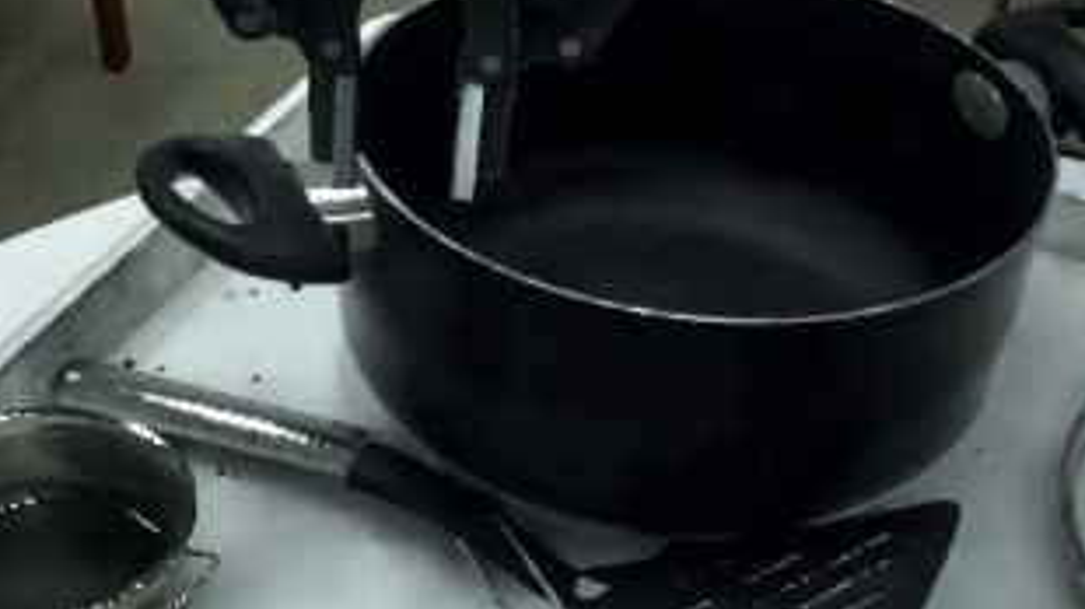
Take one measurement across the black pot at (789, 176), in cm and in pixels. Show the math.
Actual span ≈ 27.6 cm
Edge pixels: (136, 192), (1028, 282)
Span in pixels = √((1028 − 136)² + (282 − 192)²) = 897 px
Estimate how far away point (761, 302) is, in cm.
73.4
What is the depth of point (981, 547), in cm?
63.6
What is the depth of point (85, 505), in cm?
61.4
